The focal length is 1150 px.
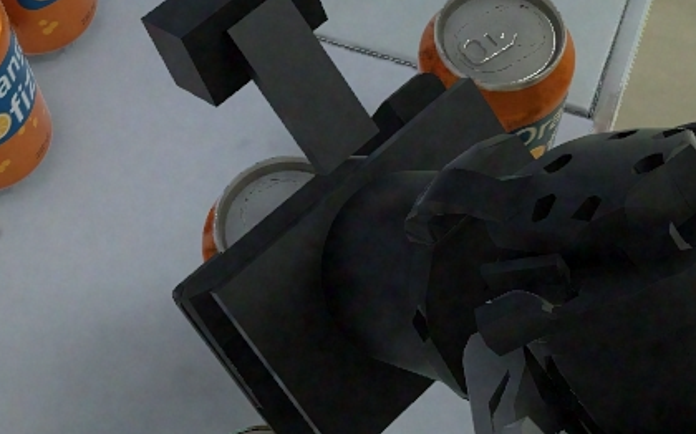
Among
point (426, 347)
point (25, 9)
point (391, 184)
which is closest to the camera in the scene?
point (426, 347)

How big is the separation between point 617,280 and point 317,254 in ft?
0.444

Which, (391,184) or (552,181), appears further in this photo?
(391,184)

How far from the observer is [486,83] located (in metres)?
0.469

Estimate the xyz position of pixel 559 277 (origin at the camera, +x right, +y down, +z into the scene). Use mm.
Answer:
(39, 11, 218)

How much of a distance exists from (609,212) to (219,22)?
13.3cm

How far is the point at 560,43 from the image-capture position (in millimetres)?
480

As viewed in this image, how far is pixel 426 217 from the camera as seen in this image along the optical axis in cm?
26.3

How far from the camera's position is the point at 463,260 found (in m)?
0.275

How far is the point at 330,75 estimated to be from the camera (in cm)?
31.4

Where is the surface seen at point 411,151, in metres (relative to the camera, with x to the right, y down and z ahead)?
(0.019, -0.019, 0.342)

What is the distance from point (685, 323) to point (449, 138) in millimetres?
153

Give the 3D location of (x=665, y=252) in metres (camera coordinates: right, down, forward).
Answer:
(0.055, 0.006, 0.205)

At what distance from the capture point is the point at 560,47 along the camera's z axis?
47.9 cm

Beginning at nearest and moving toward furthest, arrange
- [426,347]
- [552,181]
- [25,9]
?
1. [552,181]
2. [426,347]
3. [25,9]

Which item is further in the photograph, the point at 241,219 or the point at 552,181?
the point at 241,219

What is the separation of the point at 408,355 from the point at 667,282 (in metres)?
0.109

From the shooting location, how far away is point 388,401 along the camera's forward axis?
1.123 feet

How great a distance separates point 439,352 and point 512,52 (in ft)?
0.769

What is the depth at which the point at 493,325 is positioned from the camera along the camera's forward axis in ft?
0.702

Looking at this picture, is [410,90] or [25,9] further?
[25,9]

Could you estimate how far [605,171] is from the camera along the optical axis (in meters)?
0.220
